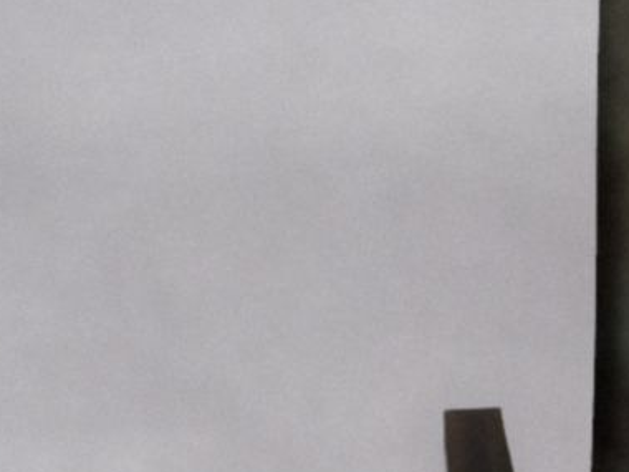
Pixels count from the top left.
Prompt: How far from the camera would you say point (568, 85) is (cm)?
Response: 19.0

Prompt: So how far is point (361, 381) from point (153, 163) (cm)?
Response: 4.3

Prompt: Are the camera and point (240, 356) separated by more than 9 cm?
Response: yes

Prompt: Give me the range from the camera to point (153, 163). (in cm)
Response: 19.8

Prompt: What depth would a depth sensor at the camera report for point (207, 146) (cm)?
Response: 19.7

